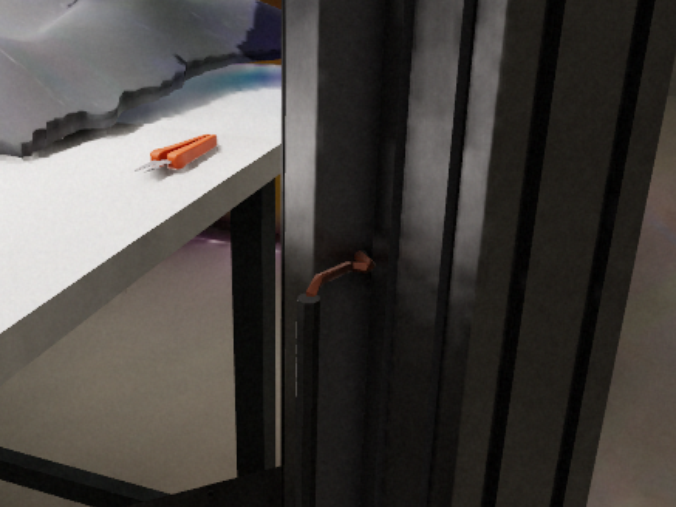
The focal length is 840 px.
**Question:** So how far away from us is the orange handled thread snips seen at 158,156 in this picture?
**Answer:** 604mm

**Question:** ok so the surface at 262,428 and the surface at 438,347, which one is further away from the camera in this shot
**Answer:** The surface at 262,428

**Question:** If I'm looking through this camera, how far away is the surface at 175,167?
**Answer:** 602mm

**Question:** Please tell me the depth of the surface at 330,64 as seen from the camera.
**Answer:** 350mm

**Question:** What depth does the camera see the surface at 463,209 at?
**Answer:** 322mm

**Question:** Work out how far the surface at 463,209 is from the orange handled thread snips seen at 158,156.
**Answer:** 338mm

